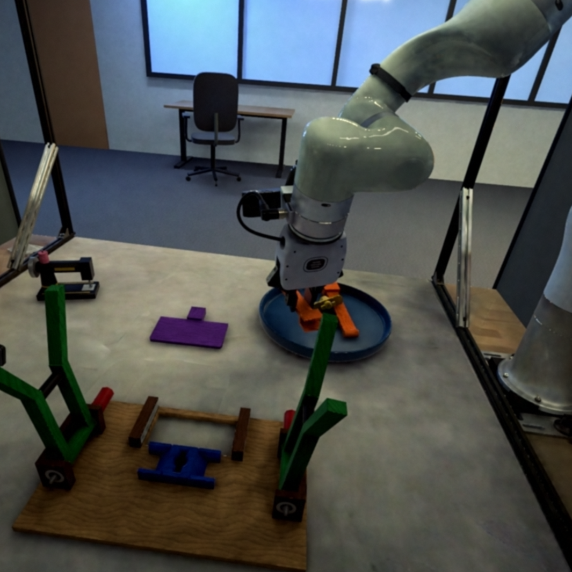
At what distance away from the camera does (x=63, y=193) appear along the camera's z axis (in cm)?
95.4

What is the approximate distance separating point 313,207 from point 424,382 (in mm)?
356

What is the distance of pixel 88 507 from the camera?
0.404 m

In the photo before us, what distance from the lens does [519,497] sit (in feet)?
1.586

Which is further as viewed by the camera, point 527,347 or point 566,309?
point 527,347

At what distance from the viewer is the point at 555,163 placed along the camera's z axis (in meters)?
1.520

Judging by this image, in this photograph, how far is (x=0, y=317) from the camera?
2.255 ft

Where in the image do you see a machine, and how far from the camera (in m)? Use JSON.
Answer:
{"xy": [86, 289], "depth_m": 0.769}

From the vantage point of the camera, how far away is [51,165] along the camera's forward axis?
88.8cm

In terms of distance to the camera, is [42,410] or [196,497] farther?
[196,497]

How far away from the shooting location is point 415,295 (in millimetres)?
905

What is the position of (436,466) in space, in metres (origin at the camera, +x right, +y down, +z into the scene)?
(0.191, 0.231, 0.508)

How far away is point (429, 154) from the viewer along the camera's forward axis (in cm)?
46.2

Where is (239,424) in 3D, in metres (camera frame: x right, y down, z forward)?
(-0.061, 0.179, 0.500)

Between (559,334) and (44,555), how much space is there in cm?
67.6

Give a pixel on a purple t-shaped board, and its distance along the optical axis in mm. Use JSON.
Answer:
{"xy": [172, 331], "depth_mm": 687}

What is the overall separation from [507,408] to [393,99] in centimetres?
46.8

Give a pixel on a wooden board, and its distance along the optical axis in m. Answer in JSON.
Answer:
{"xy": [218, 515], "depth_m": 0.413}

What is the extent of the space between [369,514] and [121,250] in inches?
32.09

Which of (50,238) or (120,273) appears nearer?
(120,273)
